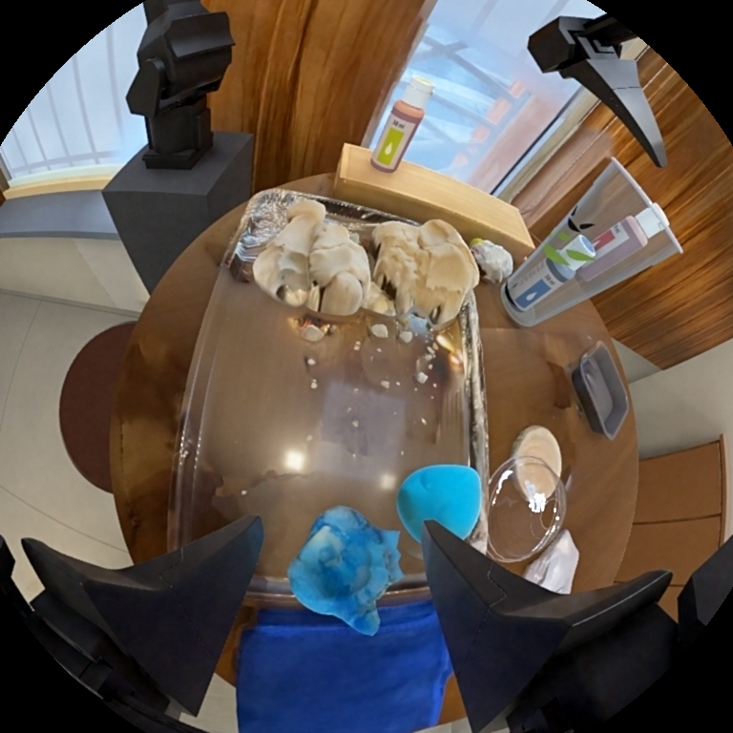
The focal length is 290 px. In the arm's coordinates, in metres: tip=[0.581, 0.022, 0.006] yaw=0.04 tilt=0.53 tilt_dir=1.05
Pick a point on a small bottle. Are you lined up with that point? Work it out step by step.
Small bottle: at (390, 153)
Where the gripper would land: (313, 508)
Error right in the picture ≈ 0.040 m
Error up in the picture ≈ 0.291 m
Picture right, in the arm's axes = (cos(yaw), sin(yaw)) = (cos(0.04), sin(0.04)) = (0.999, 0.040)
Picture up, in the arm's axes = (-sin(yaw), cos(yaw)) = (-0.040, 0.999)
Move = error right × picture right + error up × picture up = 0.040 × (0.999, 0.040) + 0.291 × (-0.040, 0.999) = (0.028, 0.292) m
Goal = tip + move = (0.581, 0.022) + (0.028, 0.292) = (0.609, 0.314) m
Length of the move = √(0.028² + 0.292²) = 0.293 m
Lined up (within 0.02 m)? 0.293 ≥ 0.02, so no
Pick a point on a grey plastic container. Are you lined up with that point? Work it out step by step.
Grey plastic container: at (604, 395)
Where the gripper would land: (313, 508)
Error right in the picture ≈ 0.357 m
Error up in the picture ≈ 0.092 m
Picture right, in the arm's axes = (cos(yaw), sin(yaw)) = (cos(0.04), sin(0.04)) = (0.999, 0.040)
Picture up, in the arm's axes = (-sin(yaw), cos(yaw)) = (-0.040, 0.999)
Move = error right × picture right + error up × picture up = 0.357 × (0.999, 0.040) + 0.092 × (-0.040, 0.999) = (0.353, 0.106) m
Goal = tip + move = (0.581, 0.022) + (0.353, 0.106) = (0.934, 0.128) m
Length of the move = √(0.353² + 0.106²) = 0.369 m
Lined up (within 0.02 m)? 0.369 ≥ 0.02, so no
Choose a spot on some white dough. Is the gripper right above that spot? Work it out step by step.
White dough: at (283, 260)
Where the gripper would land: (313, 508)
Error right in the picture ≈ -0.032 m
Error up in the picture ≈ 0.145 m
Picture right, in the arm's axes = (cos(yaw), sin(yaw)) = (cos(0.04), sin(0.04)) = (0.999, 0.040)
Picture up, in the arm's axes = (-sin(yaw), cos(yaw)) = (-0.040, 0.999)
Move = error right × picture right + error up × picture up = -0.032 × (0.999, 0.040) + 0.145 × (-0.040, 0.999) = (-0.038, 0.144) m
Goal = tip + move = (0.581, 0.022) + (-0.038, 0.144) = (0.543, 0.166) m
Length of the move = √((-0.038)² + 0.144²) = 0.149 m
Lined up (within 0.02 m)? 0.149 ≥ 0.02, so no
